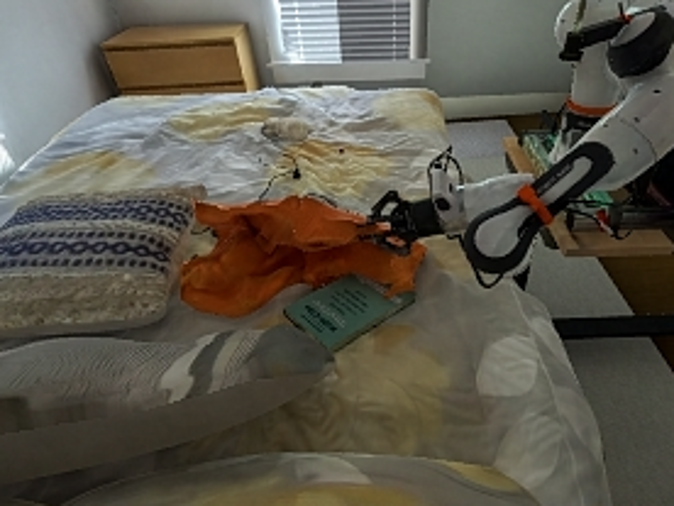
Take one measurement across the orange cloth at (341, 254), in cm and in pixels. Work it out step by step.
Real span ~ 51.9 cm
Edge pixels: (193, 258), (424, 252)
Apparent span = sqrt((424 - 193)**2 + (258 - 252)**2) = 231 px
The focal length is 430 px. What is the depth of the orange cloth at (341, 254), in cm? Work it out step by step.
Depth = focal length * real span / apparent span = 430 * 51.9 / 231 = 96.6 cm
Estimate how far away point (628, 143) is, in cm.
64.9
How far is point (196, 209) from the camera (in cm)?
85.3
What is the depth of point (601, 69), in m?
0.983
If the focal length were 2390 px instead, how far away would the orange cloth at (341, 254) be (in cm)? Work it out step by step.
Depth = focal length * real span / apparent span = 2390 * 51.9 / 231 = 537.0 cm
